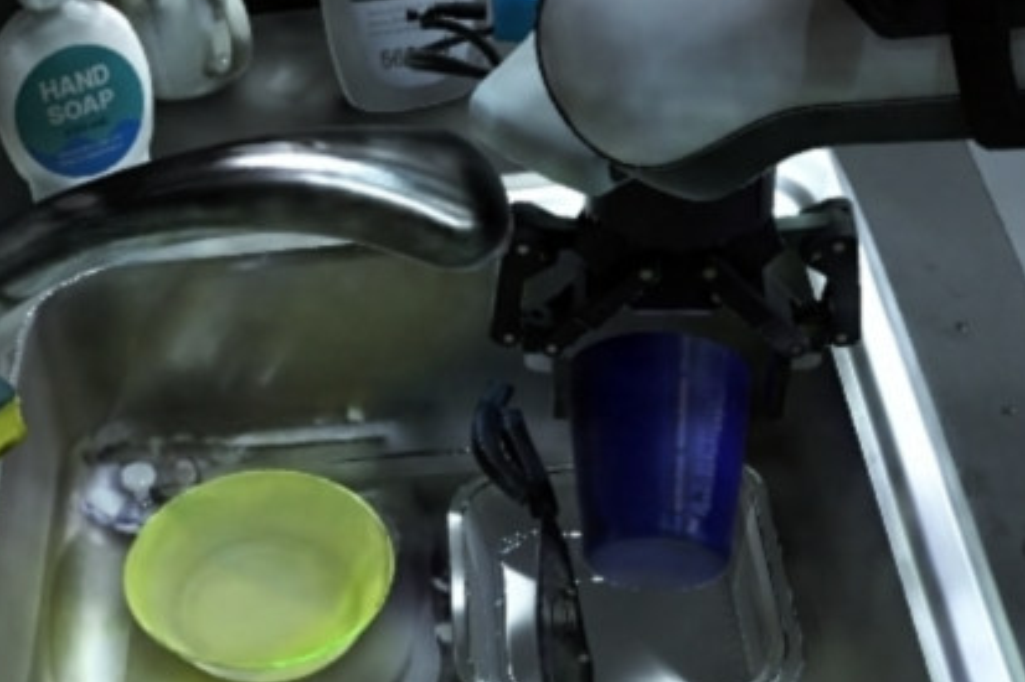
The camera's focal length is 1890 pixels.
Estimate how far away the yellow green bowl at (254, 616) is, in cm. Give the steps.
True size ≈ 12.0 cm
Opposite edges: (151, 517), (366, 625)
Apparent size = sqrt((366 - 151)^2 + (625 - 517)^2) = 241 px
Depth = focal length * true size / apparent size = 1890 * 12.0 / 241 = 94.1 cm
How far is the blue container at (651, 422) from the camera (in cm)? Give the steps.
True size ≈ 11.3 cm
Opposite edges: (660, 332), (660, 589)
Apparent size = 589 - 332 = 257 px
Depth = focal length * true size / apparent size = 1890 * 11.3 / 257 = 83.1 cm
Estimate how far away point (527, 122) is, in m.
0.675
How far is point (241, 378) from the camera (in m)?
0.977
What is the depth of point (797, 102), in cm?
51.3
